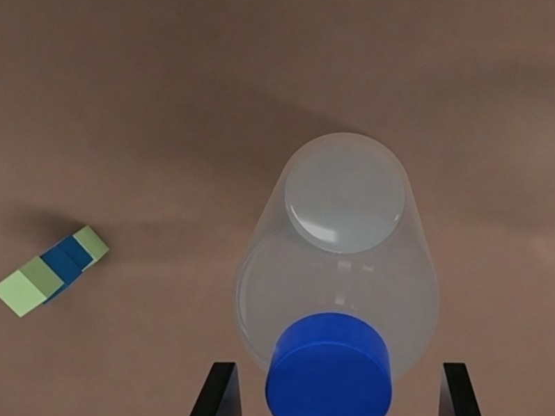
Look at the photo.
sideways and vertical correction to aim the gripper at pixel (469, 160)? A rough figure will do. Slide 0.07 metres right and 0.03 metres up.
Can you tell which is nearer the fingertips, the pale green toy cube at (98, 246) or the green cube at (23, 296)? The answer is the green cube.
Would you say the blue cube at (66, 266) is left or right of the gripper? Left, judging by the image.
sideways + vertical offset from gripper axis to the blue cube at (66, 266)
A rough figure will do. Go 0.16 metres left and 0.02 metres down.
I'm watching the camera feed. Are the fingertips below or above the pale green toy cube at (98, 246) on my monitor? The fingertips appear below the pale green toy cube at (98, 246) in the picture.
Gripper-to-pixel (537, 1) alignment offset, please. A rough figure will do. 0.10 metres right and 0.11 metres up.
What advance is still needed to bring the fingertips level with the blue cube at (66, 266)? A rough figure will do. 0.15 metres.
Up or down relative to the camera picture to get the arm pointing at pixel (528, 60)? Should be up.
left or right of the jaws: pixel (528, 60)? Should be right.
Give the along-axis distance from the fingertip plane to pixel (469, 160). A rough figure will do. Approximately 0.19 metres.
